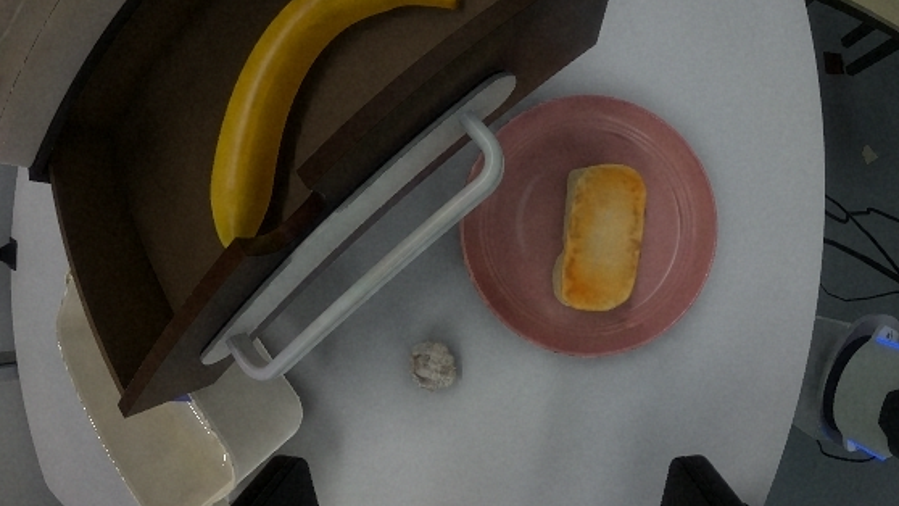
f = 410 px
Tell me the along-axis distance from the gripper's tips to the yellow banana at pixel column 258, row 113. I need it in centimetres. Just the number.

11.4

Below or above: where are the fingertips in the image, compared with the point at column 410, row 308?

below

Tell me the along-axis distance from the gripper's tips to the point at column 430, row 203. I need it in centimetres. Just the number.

26.2

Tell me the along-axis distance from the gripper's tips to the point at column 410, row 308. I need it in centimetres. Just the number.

25.5

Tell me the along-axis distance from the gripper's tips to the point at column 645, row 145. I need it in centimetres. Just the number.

24.2

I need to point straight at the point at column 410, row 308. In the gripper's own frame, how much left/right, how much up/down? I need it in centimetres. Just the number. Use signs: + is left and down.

+7.2, +2.6

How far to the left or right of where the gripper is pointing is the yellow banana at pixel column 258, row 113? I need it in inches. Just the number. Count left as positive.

+4.8

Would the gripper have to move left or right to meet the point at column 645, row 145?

right

